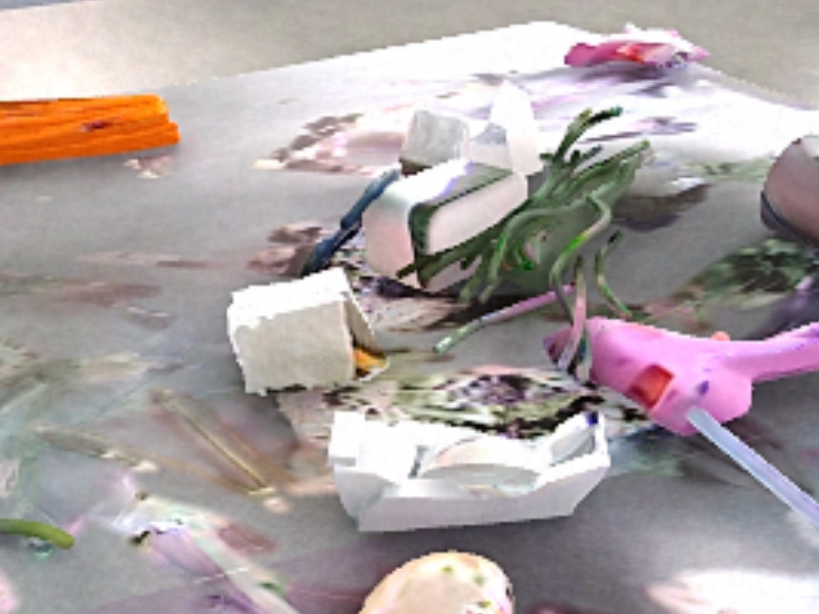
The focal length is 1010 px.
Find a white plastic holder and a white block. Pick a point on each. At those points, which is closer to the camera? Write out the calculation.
White plastic holder: at (430, 468), depth ≈ 39.5 cm
White block: at (265, 323), depth ≈ 49.0 cm
Compare the depths: 39.5 < 49.0
Closer to the camera: white plastic holder
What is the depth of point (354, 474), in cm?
39.5
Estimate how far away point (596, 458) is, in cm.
38.0
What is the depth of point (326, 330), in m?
0.493
